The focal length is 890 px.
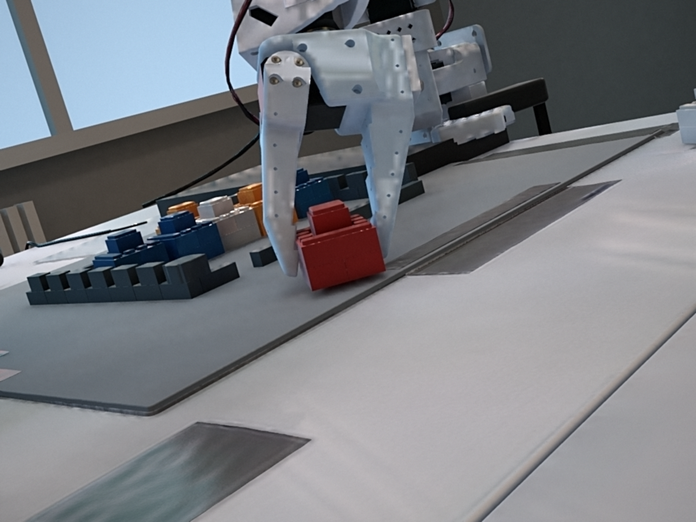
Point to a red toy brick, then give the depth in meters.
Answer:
(342,249), 0.364 meters

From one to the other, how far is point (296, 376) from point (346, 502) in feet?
0.315

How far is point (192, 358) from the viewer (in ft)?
1.066

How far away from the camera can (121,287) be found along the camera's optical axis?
47.1 centimetres

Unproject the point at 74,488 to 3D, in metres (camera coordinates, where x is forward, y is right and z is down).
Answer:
(0.240, -0.074, 0.061)

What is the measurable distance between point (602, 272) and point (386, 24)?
1.285 feet

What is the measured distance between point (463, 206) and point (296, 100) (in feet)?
0.443

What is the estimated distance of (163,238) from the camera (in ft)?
1.713

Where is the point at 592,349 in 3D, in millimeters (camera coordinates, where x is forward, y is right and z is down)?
(237, 65, 23)

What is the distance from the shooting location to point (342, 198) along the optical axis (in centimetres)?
62.5

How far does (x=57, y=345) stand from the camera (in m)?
0.412

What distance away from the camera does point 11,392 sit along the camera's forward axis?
349mm

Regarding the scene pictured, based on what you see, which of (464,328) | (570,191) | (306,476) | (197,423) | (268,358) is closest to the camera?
(306,476)

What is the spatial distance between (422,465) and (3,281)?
614 millimetres

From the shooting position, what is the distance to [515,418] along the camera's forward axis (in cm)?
20.8

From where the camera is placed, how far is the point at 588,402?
206 mm

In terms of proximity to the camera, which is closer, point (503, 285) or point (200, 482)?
point (200, 482)
